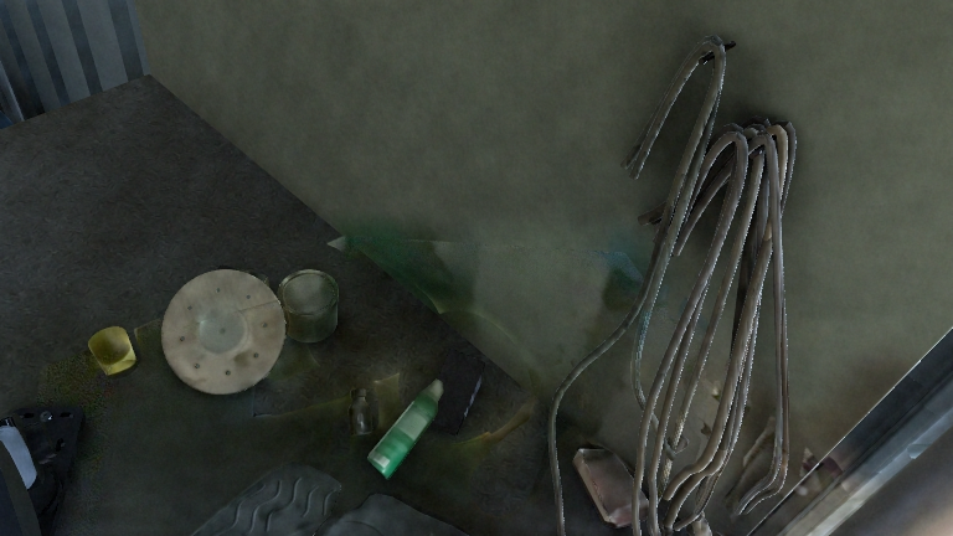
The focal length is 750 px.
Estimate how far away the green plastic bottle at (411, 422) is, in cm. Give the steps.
True size ~ 11.1 cm
Edges: (377, 468), (442, 382)
Size in the image = sqrt((442 - 377)**2 + (468 - 382)**2) = 108 px
Depth = focal length * true size / size in the image = 750 * 11.1 / 108 = 77.1 cm
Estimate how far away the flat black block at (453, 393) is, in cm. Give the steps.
True size ~ 8.7 cm
Edges: (439, 429), (469, 356)
Size in the image = sqrt((469 - 439)**2 + (429 - 356)**2) = 79 px
Depth = focal length * true size / size in the image = 750 * 8.7 / 79 = 82.6 cm
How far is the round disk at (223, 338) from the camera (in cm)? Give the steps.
True size ~ 13.9 cm
Edges: (223, 269), (223, 394)
Size in the image = 394 - 269 = 125 px
Depth = focal length * true size / size in the image = 750 * 13.9 / 125 = 83.4 cm
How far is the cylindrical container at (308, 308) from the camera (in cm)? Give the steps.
True size ~ 8.6 cm
Edges: (308, 269), (308, 342)
Size in the image = 342 - 269 = 73 px
Depth = focal length * true size / size in the image = 750 * 8.6 / 73 = 88.4 cm
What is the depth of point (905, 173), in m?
0.457
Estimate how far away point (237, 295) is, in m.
0.837
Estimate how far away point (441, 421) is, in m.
0.827
